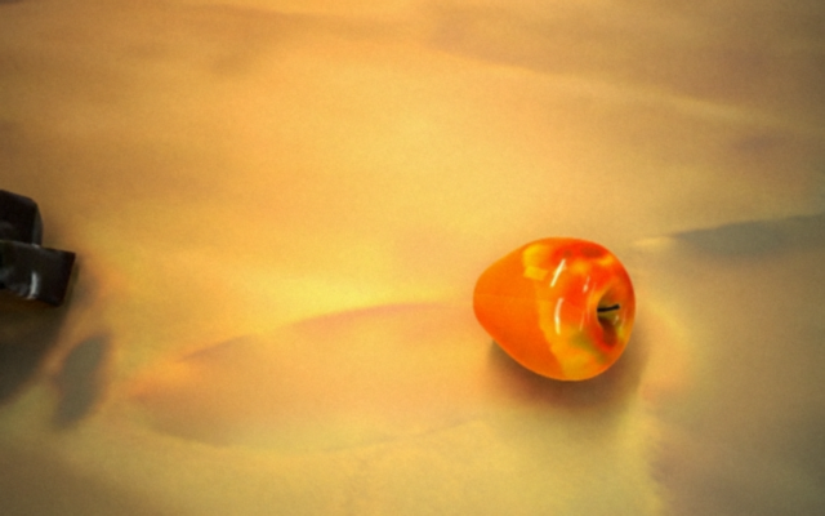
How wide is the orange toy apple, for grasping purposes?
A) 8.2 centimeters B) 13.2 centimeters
A) 8.2 centimeters
